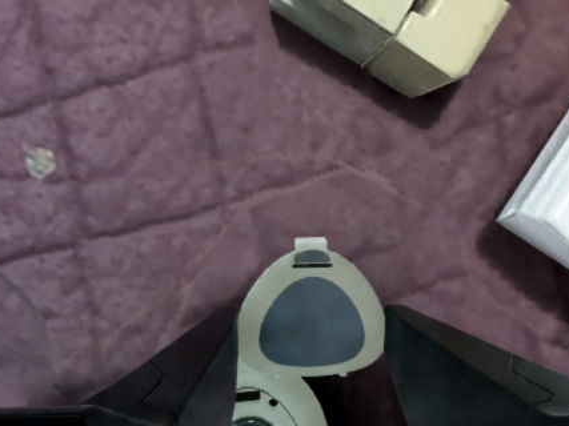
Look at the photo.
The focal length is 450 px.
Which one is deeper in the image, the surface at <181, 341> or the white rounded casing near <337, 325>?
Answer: The white rounded casing near <337, 325>.
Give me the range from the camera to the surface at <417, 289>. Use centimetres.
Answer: ~16.7 centimetres.
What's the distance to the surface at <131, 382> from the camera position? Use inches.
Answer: ~2.6 inches.
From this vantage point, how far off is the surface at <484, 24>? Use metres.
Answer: ~0.133 metres.
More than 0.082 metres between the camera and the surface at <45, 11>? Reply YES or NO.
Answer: YES.
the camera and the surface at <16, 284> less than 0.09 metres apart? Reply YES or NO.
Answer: NO.
